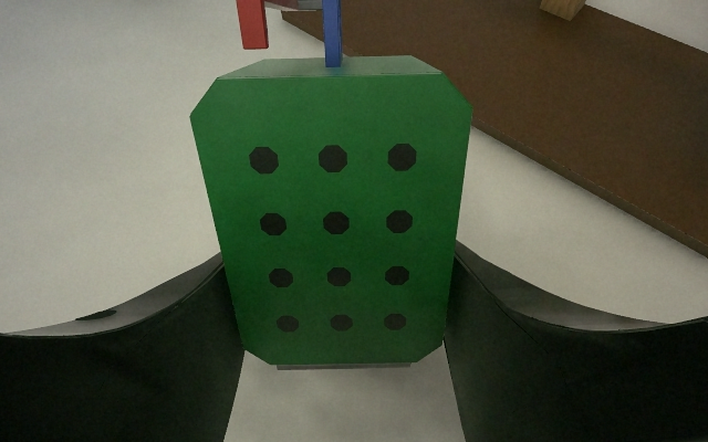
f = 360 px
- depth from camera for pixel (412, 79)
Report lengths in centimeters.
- 8.1 cm
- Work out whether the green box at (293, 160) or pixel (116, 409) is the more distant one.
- The green box at (293, 160)
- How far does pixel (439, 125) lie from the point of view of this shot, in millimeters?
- 86 mm
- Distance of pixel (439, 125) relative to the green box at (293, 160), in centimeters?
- 3.6 cm
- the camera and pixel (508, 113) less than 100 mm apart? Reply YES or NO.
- NO
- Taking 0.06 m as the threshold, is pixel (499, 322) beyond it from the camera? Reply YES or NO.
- YES
